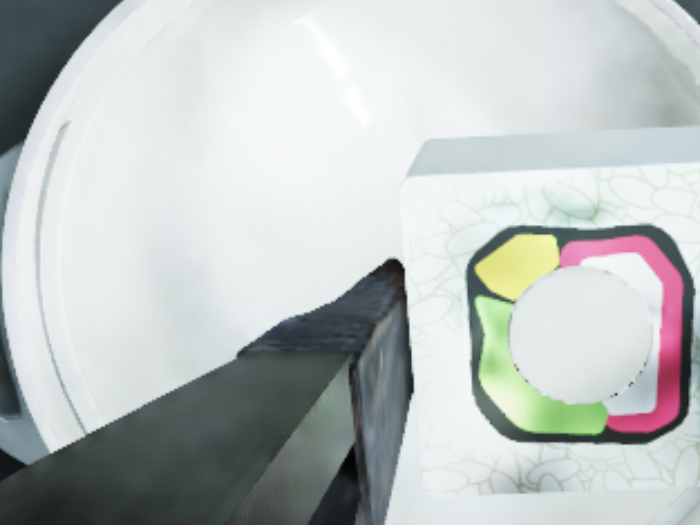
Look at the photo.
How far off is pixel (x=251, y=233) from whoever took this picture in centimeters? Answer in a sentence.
The depth of pixel (x=251, y=233) is 24.5 centimetres.
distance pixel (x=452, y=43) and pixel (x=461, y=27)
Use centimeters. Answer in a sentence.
As the crow flies, pixel (x=452, y=43) to pixel (x=461, y=27) is 0.3 centimetres.
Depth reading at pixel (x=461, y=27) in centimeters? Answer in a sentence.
From the viewpoint of this photo, pixel (x=461, y=27) is 22.7 centimetres away.
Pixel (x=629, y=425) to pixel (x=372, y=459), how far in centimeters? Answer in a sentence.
Pixel (x=372, y=459) lies at a distance from pixel (x=629, y=425) of about 3.0 centimetres.
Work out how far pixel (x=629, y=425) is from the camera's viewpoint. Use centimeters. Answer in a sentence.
Along the camera's viewing axis, pixel (x=629, y=425) is 13.9 centimetres out.
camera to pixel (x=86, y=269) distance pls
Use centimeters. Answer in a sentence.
From where the picture was taken, pixel (x=86, y=269) is about 21.2 centimetres away.
